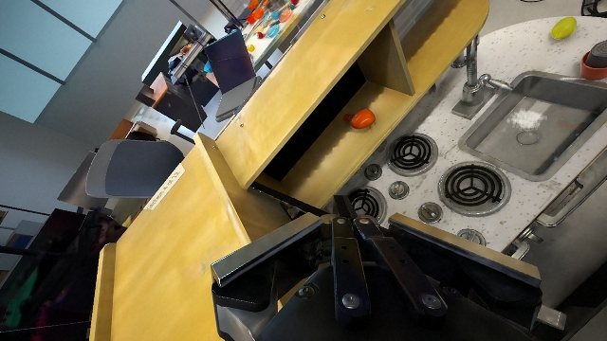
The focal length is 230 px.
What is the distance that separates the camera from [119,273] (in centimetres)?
37.3

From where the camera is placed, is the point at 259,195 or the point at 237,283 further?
the point at 259,195

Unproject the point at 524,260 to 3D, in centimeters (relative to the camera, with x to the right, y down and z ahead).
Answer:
(80.1, 32.4, 82.1)

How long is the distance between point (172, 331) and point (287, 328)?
262 millimetres

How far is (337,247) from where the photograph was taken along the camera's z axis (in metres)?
0.095

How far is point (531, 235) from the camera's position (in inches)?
18.12

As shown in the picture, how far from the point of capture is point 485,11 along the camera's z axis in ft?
1.356

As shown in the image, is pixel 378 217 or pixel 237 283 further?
pixel 378 217

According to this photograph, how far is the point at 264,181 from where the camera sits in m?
0.438

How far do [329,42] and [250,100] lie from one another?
16.4 cm

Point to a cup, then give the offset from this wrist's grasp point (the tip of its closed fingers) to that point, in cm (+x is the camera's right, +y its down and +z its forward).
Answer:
(597, 72), offset (56.7, -22.5, 28.8)

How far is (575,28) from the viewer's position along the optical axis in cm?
52.5

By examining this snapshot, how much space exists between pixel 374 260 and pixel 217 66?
127.3 centimetres

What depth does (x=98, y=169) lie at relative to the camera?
1039 millimetres

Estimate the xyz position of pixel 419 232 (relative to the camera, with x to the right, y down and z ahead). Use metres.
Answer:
(0.056, 0.030, 0.109)

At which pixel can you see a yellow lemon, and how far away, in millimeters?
(564, 31), 524 millimeters

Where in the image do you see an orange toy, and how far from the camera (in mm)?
[364,116], 432 mm

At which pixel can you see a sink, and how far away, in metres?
[537, 133], 0.554 metres

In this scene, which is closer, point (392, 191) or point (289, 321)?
point (289, 321)

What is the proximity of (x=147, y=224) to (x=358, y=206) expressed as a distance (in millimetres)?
503

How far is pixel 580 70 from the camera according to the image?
1.595 ft
